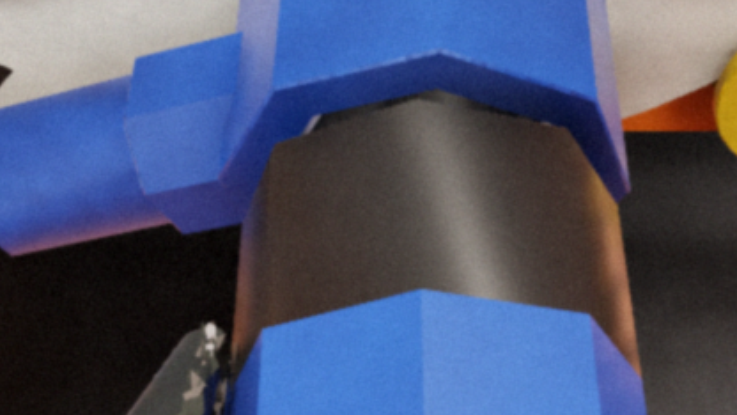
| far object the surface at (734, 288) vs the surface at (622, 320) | surface at (734, 288) |
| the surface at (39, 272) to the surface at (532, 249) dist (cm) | 13.6 |
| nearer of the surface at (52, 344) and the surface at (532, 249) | surface at (532, 249) |
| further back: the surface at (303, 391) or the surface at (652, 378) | surface at (652, 378) |
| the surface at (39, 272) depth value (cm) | 20.7 |
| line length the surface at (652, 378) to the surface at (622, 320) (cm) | 9.3 |
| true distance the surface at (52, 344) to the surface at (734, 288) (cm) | 11.8 |
